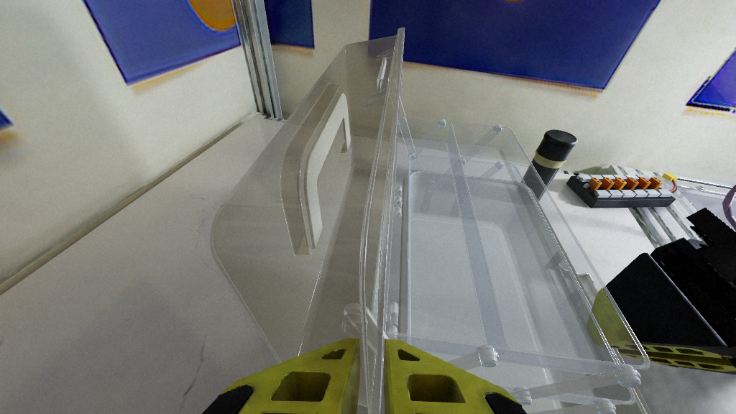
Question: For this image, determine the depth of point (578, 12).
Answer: About 41 cm.

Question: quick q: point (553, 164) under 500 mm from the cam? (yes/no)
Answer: Yes.

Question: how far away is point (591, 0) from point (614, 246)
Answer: About 36 cm.

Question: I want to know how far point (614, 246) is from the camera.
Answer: About 37 cm.

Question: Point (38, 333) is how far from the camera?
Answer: About 25 cm.

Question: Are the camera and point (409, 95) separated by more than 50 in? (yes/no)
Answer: No.

